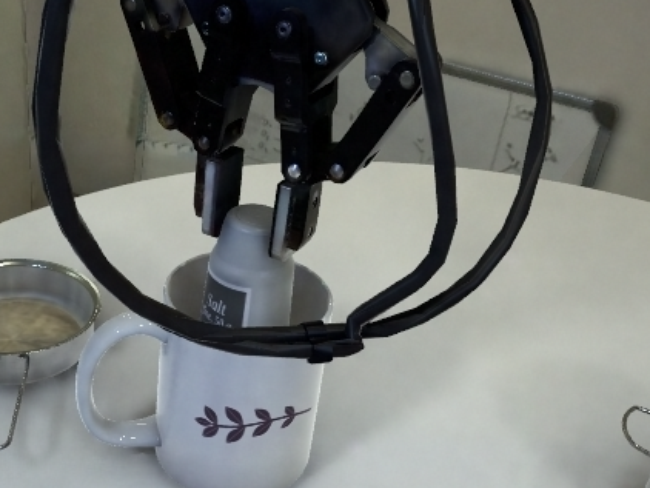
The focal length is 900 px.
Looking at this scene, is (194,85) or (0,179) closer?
(194,85)

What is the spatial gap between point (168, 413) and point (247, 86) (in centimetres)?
16.3

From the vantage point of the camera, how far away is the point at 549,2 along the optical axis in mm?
1462

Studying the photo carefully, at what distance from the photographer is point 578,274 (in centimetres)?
69.2

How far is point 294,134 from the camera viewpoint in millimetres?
354

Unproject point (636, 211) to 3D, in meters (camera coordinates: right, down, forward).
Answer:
(0.277, -0.029, 0.809)

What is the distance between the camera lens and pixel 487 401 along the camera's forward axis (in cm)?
54.0

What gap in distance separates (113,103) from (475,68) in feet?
2.58

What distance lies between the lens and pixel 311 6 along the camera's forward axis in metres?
0.33

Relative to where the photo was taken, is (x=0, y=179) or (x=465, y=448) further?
(x=0, y=179)

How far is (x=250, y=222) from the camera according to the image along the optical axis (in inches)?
15.25

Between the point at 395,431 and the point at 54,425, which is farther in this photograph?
the point at 395,431

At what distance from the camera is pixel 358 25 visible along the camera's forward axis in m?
0.33

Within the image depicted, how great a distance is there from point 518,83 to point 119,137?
872mm

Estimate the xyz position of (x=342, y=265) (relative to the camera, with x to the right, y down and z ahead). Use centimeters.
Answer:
(1.3, 1.6, 65.7)

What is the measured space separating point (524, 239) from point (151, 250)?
299mm

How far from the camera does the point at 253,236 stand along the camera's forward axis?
0.38 metres
